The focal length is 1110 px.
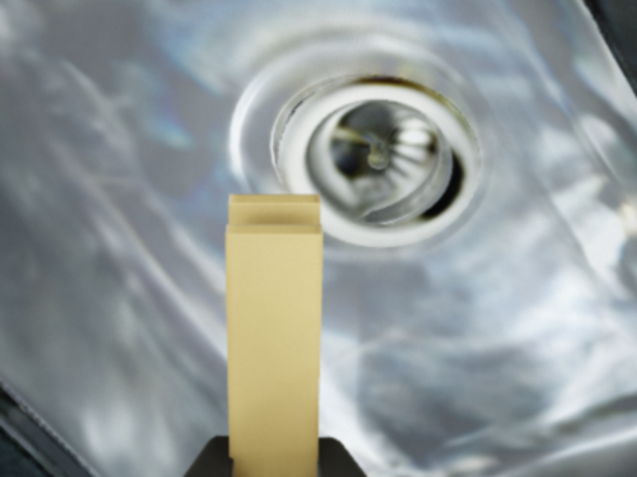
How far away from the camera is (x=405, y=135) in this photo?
624 millimetres

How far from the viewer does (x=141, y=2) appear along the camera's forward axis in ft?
1.856

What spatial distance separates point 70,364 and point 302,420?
477 millimetres

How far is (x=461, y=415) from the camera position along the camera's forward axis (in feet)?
2.325

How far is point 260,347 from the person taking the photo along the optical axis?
4.86 inches

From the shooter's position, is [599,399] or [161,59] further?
[599,399]

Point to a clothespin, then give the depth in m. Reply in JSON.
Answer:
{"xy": [261, 271], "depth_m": 0.119}

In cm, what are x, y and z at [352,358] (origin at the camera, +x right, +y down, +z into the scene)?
(2.1, 7.5, 69.3)

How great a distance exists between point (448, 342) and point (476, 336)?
18 mm

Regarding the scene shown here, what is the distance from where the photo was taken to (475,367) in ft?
2.250

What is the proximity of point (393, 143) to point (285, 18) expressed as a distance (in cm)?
10.5

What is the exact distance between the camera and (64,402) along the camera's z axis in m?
0.570

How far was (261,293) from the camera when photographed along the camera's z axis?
12.0 cm

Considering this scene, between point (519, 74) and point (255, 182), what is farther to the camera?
point (255, 182)

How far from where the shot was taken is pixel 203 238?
64.8 cm

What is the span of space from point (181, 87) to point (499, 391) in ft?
0.903

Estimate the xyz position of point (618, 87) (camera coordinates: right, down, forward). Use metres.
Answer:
(0.148, -0.075, 0.554)

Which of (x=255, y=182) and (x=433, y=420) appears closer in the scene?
(x=255, y=182)
